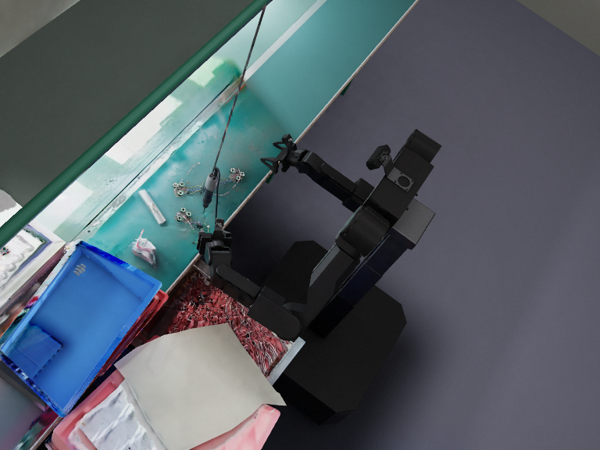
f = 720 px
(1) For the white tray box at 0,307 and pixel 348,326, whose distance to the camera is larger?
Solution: Pixel 348,326.
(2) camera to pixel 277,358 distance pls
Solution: Roughly 2.42 m.
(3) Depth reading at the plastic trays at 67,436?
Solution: Roughly 1.88 m.
